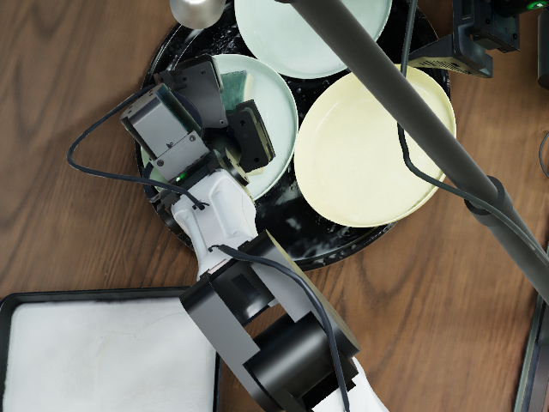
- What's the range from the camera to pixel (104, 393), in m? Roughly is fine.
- 1.6 meters
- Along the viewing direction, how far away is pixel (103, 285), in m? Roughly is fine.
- 1.7 meters
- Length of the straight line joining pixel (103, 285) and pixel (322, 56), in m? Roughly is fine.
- 0.4 meters
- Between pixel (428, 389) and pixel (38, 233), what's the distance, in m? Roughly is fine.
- 0.5 meters
